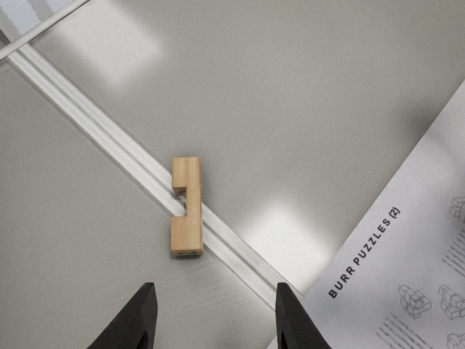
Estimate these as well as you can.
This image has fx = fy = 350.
wrist view, how much up or down to line the jaws with point (345, 294) in inches? Use a full sentence.
In tool coordinates, the vertical delta from the gripper's pointing axis to point (345, 294) is 3.0 inches down.

wrist view, how much up or down to line the jaws with point (456, 98) in inches? Use a full sentence.
In tool coordinates, the vertical delta from the gripper's pointing axis to point (456, 98) is 0.3 inches up.

Along the approach direction, how far is the light wooden burr stick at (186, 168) past the fingertips in inches? Use a full sentence.
Moving straight along its axis, the tool tip reaches the level of the light wooden burr stick after 4.6 inches.

What depth would a depth sensor at the camera report for point (456, 98) in inches? Use a full sentence.
Point (456, 98) is at a depth of 10.7 inches.

Sideways move to line up with the light wooden burr stick, please. Measure in inches. Use a full sentence.
To be in line with the light wooden burr stick, the fingertips should slide 1.0 inches to the left.

How much space is there between your fingertips and point (444, 129) in inches? Use a full sentence.
Measured from the fingertips, point (444, 129) is 9.0 inches away.

Is the gripper currently to the right of point (456, 98), so that it must move left? (yes/no)
no

